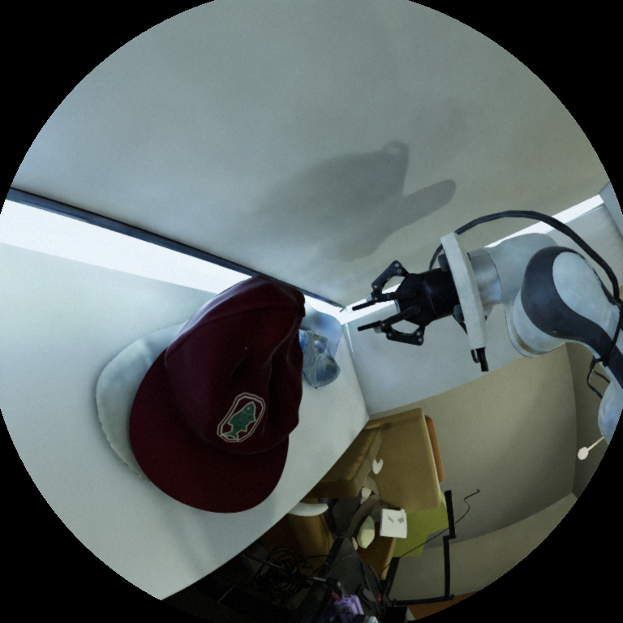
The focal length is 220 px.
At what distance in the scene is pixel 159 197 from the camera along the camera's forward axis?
6.57 inches

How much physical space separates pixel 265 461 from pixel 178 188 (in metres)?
0.30

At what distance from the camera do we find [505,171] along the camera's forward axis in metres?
0.24

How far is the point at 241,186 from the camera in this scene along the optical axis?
20.0 centimetres

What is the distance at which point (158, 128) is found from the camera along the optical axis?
103 mm

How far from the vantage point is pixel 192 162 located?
0.490 feet

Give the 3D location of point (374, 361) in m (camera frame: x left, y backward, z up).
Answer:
(-0.227, -0.776, -0.180)

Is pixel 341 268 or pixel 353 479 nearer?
pixel 341 268

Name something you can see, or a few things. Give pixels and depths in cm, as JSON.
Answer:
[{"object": "maroon cap", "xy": [208, 448], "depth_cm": 17.2}]

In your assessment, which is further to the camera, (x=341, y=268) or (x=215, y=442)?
(x=341, y=268)

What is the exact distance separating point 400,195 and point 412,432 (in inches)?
48.63

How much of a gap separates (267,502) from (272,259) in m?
0.38

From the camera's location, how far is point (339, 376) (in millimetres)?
647

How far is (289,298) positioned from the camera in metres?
0.21

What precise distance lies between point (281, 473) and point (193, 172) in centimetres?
33.1

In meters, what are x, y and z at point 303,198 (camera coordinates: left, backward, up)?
(0.009, -0.247, 0.136)

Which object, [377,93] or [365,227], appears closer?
[377,93]

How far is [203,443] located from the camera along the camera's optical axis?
17.1 cm
